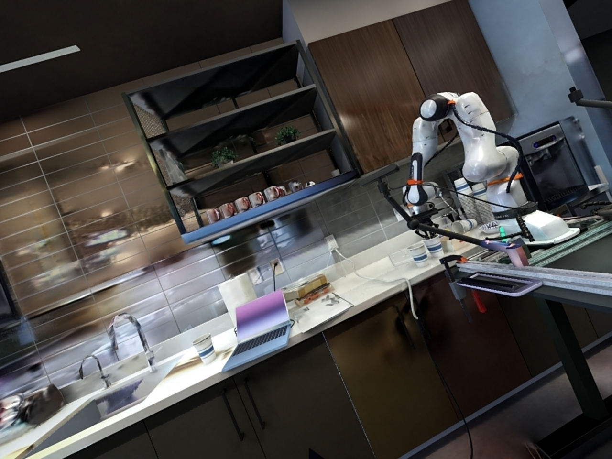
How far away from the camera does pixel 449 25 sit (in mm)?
1522

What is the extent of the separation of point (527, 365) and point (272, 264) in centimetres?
153.9

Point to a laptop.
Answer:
(258, 329)

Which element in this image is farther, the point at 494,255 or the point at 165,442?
the point at 165,442

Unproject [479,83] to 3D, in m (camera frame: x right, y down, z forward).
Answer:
(1.188, -0.995, 1.519)

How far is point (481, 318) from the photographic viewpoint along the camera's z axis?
3.771 ft

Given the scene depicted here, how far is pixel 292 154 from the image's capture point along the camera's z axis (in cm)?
153.7

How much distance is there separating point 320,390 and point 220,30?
2.248 metres

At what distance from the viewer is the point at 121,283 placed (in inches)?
59.17

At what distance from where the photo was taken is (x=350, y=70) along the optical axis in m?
1.417

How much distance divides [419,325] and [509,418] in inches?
28.05

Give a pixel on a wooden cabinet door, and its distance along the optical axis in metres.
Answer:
(368, 107), 1.414 metres

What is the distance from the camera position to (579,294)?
555 mm

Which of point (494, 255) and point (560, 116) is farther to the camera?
point (560, 116)

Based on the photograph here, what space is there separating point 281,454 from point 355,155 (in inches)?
62.26

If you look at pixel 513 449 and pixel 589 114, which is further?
pixel 589 114

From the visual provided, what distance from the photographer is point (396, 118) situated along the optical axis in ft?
4.695

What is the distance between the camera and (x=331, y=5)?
1.455m

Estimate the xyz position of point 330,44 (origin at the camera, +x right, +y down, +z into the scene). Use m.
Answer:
(0.153, -1.174, 1.412)
